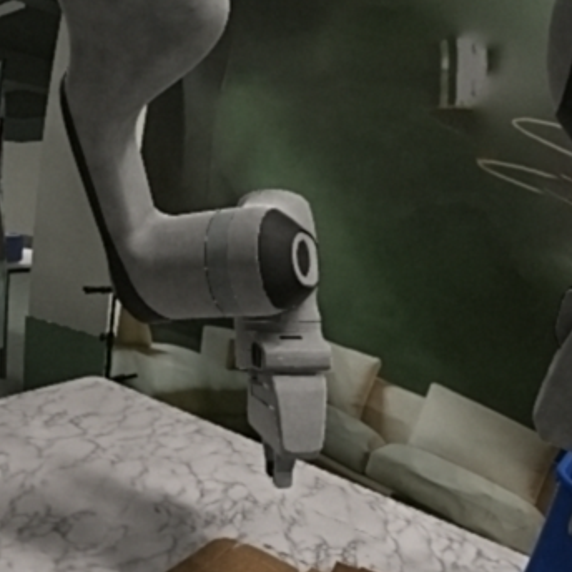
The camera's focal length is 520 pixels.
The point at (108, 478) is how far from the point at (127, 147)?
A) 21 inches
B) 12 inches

A)

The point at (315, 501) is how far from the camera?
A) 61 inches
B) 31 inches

B)

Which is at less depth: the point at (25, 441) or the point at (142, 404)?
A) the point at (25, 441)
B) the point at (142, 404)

A)

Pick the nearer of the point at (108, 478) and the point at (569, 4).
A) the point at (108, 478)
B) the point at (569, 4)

B)

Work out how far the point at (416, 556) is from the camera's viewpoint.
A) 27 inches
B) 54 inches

A)

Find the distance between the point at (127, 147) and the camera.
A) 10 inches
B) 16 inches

B)

